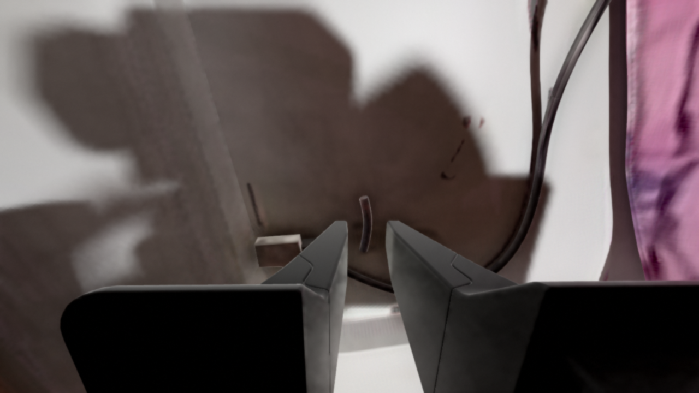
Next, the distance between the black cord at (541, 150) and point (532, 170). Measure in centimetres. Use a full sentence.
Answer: The real-world distance between the black cord at (541, 150) and point (532, 170) is approximately 1.0 cm.
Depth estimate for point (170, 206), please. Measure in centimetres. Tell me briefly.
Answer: The distance between the lens and point (170, 206) is 9.5 cm.
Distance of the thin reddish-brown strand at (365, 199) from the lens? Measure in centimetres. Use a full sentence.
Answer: The thin reddish-brown strand at (365, 199) has a depth from the camera of 11.2 cm.
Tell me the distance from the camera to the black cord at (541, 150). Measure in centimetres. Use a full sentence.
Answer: The photo places the black cord at (541, 150) at a depth of 10.8 cm.
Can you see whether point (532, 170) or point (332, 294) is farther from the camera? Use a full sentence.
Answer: Comparing how far point (532, 170) and point (332, 294) are from the camera, the farther is point (532, 170).
